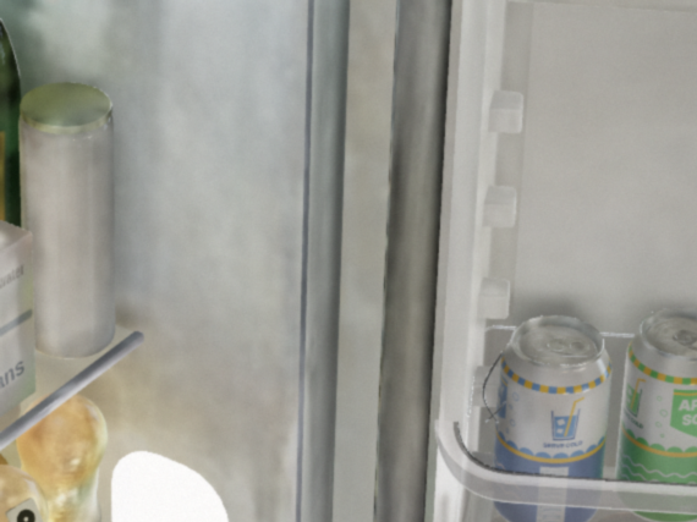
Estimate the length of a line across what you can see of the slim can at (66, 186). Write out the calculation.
True size ≈ 17.2 cm
Edge pixels: (65, 82), (70, 359)
Size in the image = √((70 − 65)² + (359 − 82)²) = 277 px
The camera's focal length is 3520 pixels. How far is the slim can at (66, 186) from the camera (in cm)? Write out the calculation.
Distance = focal length × true size / size in the image = 3520 × 17.2 / 277 = 218.6 cm
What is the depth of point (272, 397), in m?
2.145
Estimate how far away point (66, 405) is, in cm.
218.6
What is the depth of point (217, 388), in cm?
217.6
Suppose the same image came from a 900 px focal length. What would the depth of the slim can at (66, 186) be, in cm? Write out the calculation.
Distance = focal length × true size / size in the image = 900 × 17.2 / 277 = 55.9 cm
